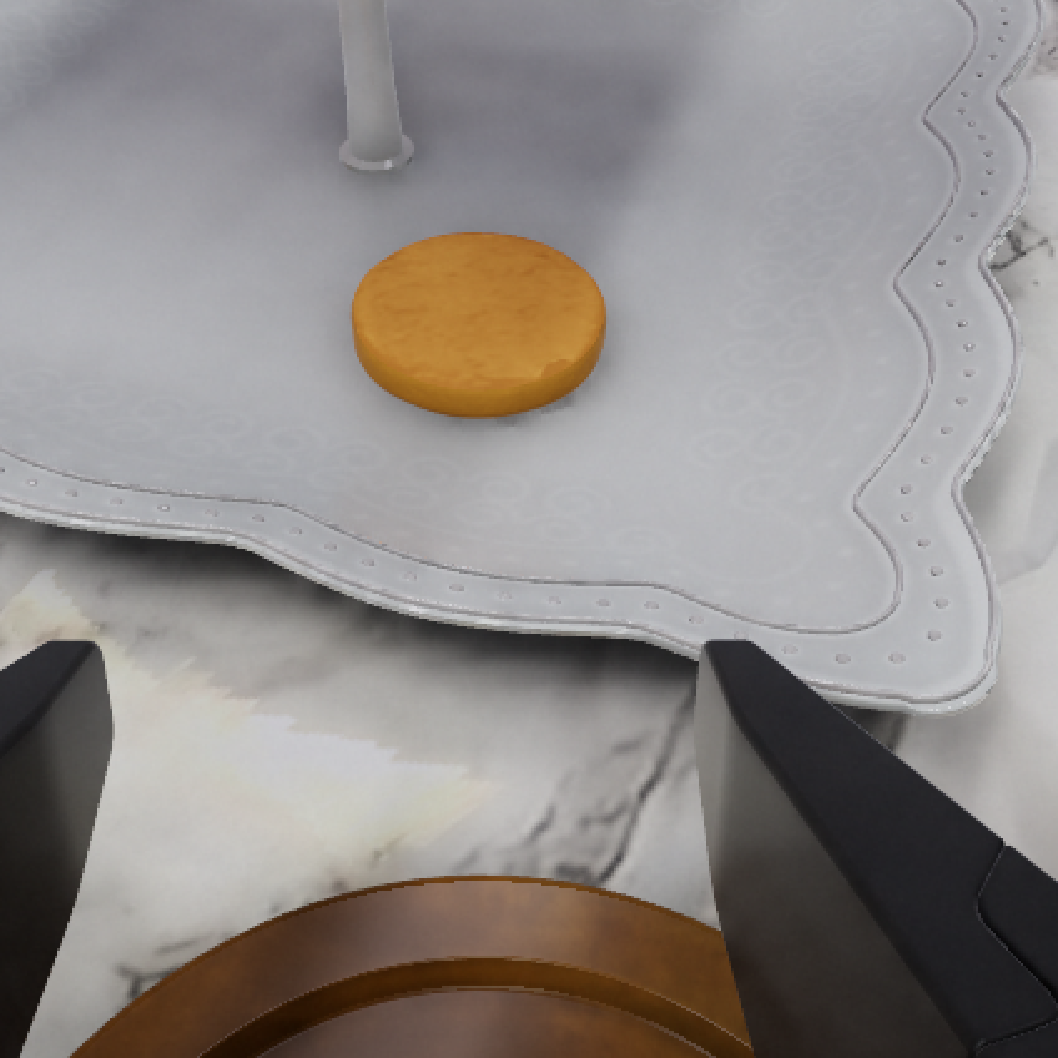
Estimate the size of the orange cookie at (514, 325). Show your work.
Real span ≈ 4.2 cm
Edge pixels: (351, 325), (605, 325)
Apparent span = 605 − 351 = 254 px
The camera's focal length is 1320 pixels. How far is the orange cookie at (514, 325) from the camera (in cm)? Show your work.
Distance = focal length × real span ÷ apparent span = 1320 × 4.2 ÷ 254 = 21.8 cm
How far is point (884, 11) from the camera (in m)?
0.29
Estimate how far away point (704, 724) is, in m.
0.11
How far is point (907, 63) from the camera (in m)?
0.27
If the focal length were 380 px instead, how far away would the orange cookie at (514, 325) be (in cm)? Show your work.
Distance = focal length × real span ÷ apparent span = 380 × 4.2 ÷ 254 = 6.3 cm
